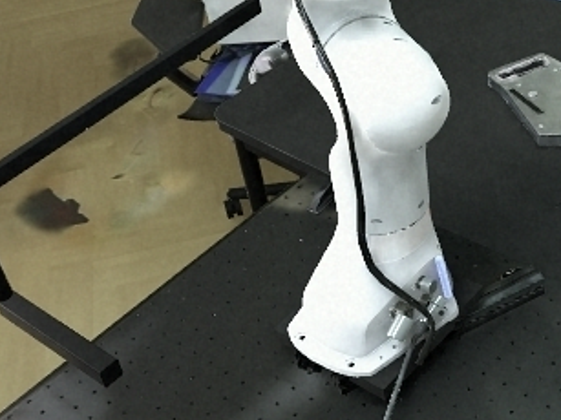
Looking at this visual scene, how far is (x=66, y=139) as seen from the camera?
1381 mm

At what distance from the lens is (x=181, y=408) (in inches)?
48.32

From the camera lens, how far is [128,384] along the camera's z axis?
127.5 cm

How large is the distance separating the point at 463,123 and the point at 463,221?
267 millimetres

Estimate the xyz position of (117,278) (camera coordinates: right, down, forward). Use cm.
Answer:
(-43.6, 18.6, 271.4)

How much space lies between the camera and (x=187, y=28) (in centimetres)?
235.2

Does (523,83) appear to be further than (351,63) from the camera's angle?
Yes

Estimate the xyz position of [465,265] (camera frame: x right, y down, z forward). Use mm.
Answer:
(251, 76, 1330)

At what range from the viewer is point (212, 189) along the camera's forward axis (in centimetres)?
294.9

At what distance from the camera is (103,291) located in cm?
268.4

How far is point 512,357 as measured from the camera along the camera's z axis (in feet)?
3.907

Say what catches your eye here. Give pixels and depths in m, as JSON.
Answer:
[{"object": "silver plate", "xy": [543, 94], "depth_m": 1.721}]

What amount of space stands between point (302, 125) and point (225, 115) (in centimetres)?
15.8

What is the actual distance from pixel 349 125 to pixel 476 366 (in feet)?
1.259

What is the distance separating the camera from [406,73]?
947 millimetres

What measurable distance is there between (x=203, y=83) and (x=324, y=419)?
133.6 cm
